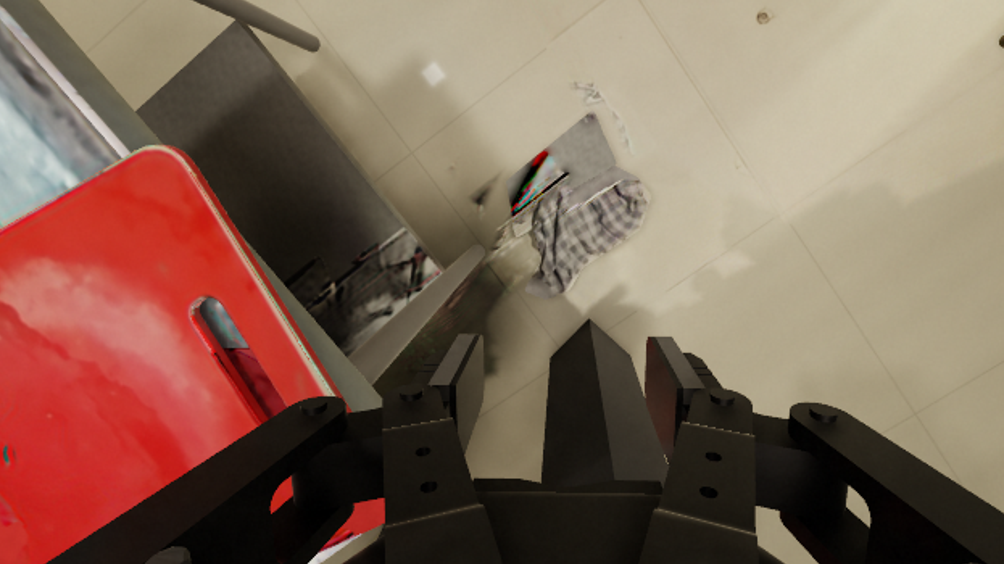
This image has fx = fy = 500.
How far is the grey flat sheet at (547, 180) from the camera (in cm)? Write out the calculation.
Actual size ≈ 27.1 cm
Endpoints: (511, 208), (604, 137)
Size in pixels = √((604 − 511)² + (208 − 137)²) = 117 px
Depth = focal length × actual size ÷ size in pixels = 500 × 27.1 ÷ 117 = 115.8 cm
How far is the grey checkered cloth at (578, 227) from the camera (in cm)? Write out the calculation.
Actual size ≈ 30.1 cm
Endpoints: (540, 261), (637, 178)
Size in pixels = √((637 − 540)² + (261 − 178)²) = 128 px
Depth = focal length × actual size ÷ size in pixels = 500 × 30.1 ÷ 128 = 117.6 cm
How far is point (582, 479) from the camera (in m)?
0.66
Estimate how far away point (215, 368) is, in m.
0.29
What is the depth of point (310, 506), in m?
0.10
